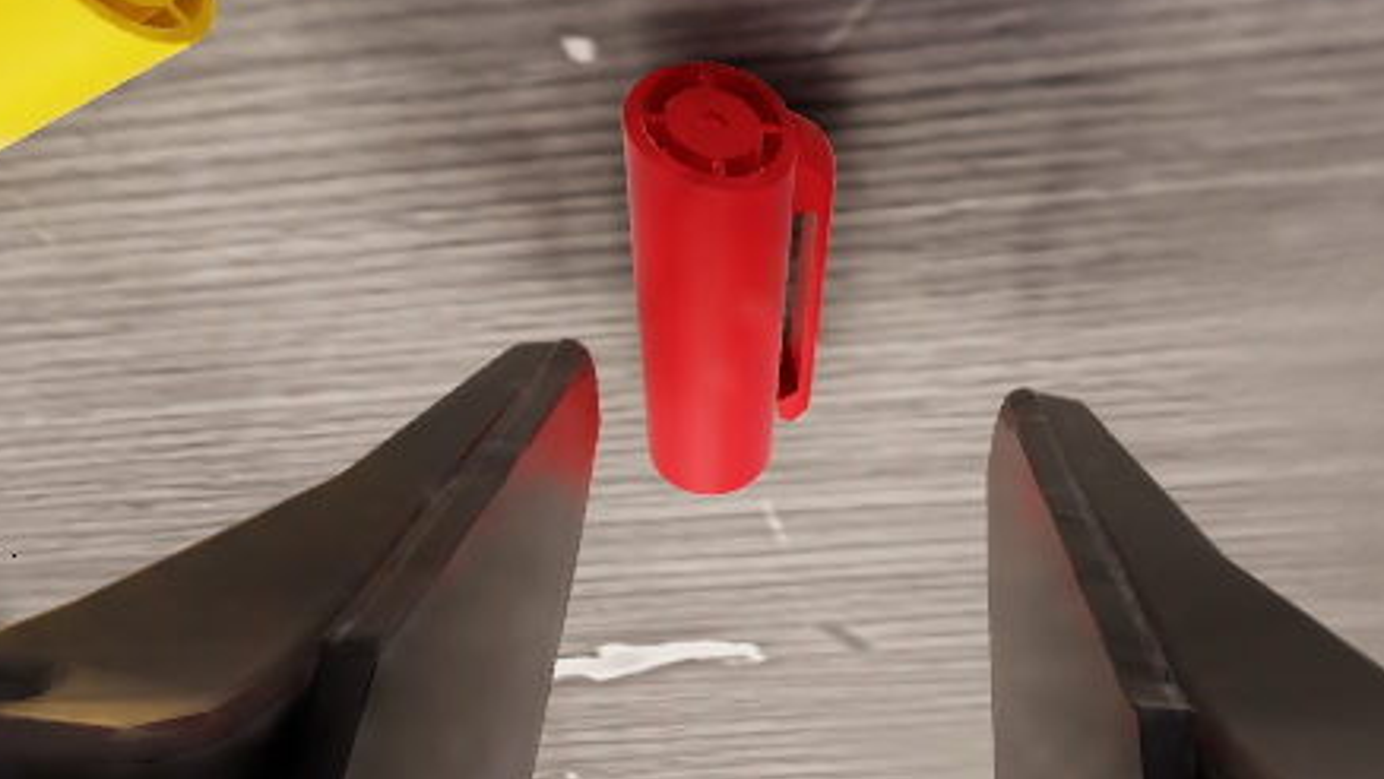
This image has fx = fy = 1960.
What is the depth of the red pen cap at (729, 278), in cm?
14.5
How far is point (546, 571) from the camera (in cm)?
13.6
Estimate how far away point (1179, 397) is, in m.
0.17
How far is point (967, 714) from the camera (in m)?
0.22
